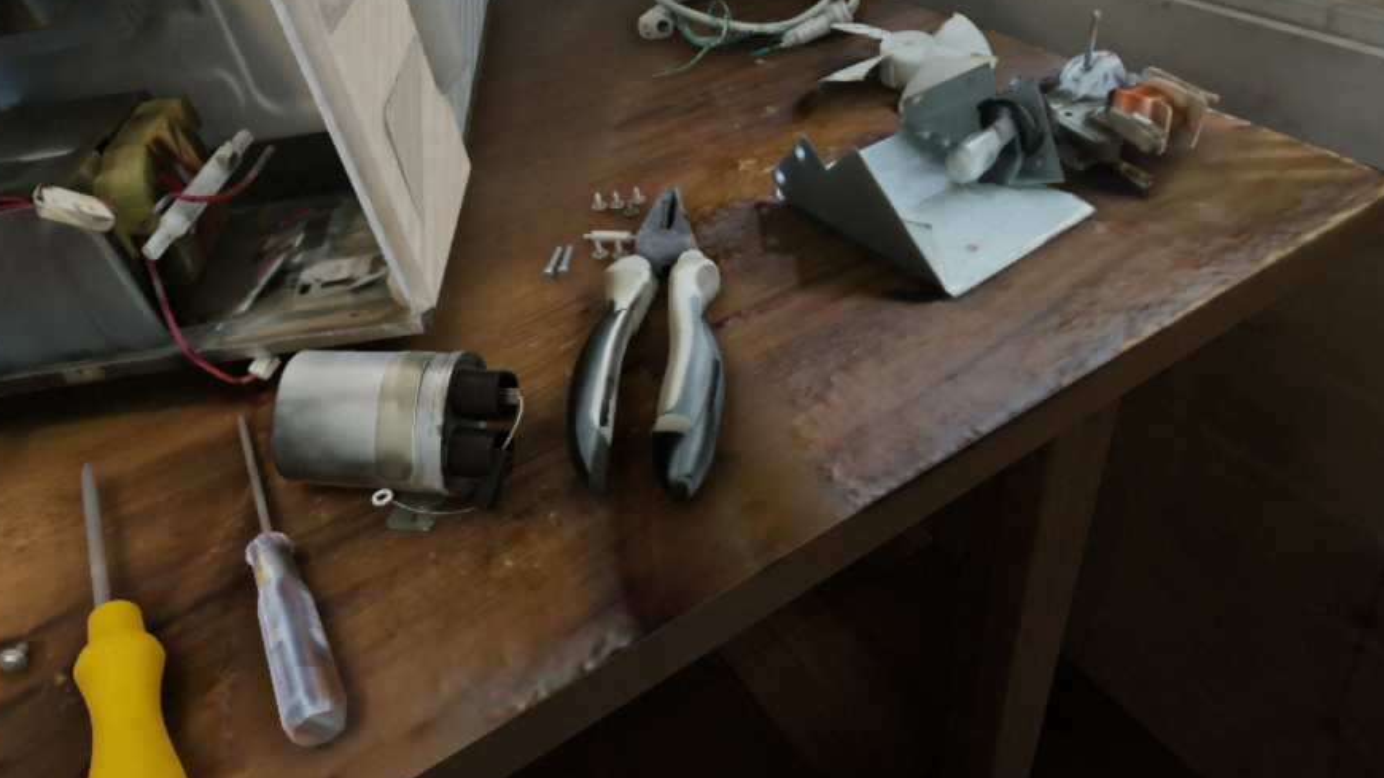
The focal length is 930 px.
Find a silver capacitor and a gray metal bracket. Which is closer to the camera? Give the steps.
Silver capacitor: at (338, 401), depth ≈ 35.0 cm
Gray metal bracket: at (971, 143), depth ≈ 45.0 cm
Compare the depths: 35.0 < 45.0
Closer: silver capacitor
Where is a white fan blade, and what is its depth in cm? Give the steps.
Position in the image: (942, 54)
Edges: (843, 69), (997, 57)
Apparent span = √((997 - 843)² + (69 - 57)²) = 154 px
True span ≈ 8.8 cm
Distance = focal length × true span / apparent span = 930 × 8.8 / 154 = 53.1 cm
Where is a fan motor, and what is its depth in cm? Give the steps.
Position in the image: (1106, 102)
Edges: (1075, 169), (1149, 66)
Apparent span = √((1149 - 1075)² + (169 - 66)²) = 127 px
True span ≈ 6.2 cm
Distance = focal length × true span / apparent span = 930 × 6.2 / 127 = 45.4 cm
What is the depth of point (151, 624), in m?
0.329
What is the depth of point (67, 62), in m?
0.452
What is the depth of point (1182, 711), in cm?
96.5
